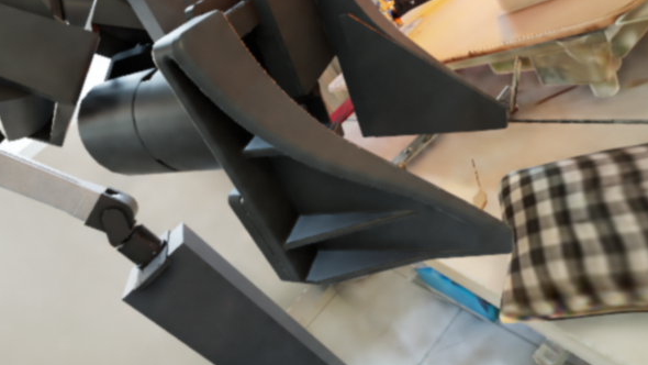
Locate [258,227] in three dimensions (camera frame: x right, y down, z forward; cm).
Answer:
(-2.3, 1.5, 12.2)

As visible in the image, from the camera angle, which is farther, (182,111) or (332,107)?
(332,107)

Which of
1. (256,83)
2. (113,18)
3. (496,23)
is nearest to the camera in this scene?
(256,83)

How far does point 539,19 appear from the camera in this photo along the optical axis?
22.1 centimetres

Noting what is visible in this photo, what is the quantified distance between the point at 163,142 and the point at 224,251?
110.7 cm

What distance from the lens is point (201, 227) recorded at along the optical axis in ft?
3.832

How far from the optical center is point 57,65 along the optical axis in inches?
5.75

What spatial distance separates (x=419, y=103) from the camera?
0.183 meters

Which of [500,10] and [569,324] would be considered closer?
[569,324]

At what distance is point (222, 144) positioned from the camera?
0.335ft

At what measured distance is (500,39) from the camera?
0.238 m

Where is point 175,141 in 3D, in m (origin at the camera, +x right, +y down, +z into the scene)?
(-0.068, -0.019, 0.162)

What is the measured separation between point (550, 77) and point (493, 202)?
9.8 cm

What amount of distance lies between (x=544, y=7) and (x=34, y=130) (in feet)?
1.030

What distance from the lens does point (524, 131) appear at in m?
0.251

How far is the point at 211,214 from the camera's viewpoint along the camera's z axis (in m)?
1.177

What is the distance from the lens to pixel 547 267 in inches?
5.32

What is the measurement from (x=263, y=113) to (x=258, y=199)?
1.23 inches

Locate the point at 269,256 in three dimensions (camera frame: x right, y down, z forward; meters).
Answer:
(-0.021, 0.028, 0.134)

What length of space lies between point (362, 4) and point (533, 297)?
14.6 cm

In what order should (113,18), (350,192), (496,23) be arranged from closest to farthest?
(350,192), (113,18), (496,23)

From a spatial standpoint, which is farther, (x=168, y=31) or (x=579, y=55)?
(x=579, y=55)

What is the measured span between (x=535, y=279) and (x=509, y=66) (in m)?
0.194
